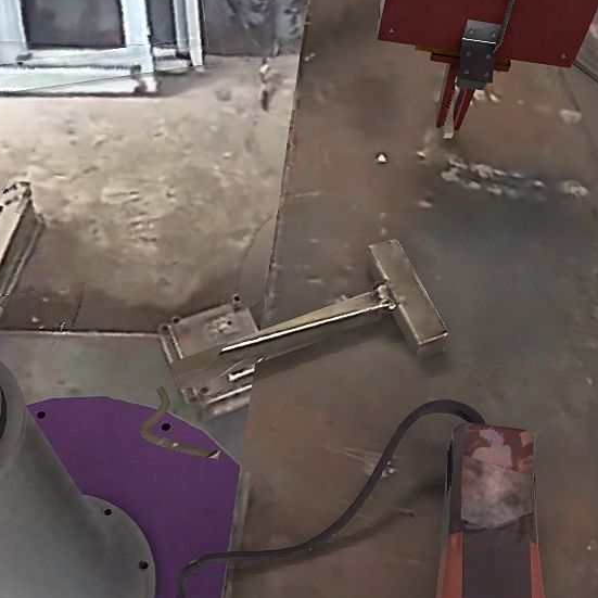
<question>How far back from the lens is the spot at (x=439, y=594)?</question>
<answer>The camera is 45.3 cm from the spot at (x=439, y=594).</answer>
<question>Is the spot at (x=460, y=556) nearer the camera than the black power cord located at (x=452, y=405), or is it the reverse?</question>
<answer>The spot at (x=460, y=556) sits closer.</answer>
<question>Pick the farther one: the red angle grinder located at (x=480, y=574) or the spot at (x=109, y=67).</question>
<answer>The spot at (x=109, y=67), it's more distant.</answer>
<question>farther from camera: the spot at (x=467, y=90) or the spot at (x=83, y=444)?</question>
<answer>Probably the spot at (x=83, y=444).</answer>
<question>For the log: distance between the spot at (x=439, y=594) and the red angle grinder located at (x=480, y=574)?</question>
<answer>Looks like 3.2 cm.</answer>
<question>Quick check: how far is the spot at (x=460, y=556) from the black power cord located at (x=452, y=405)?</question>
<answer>Looks like 10.1 cm.</answer>
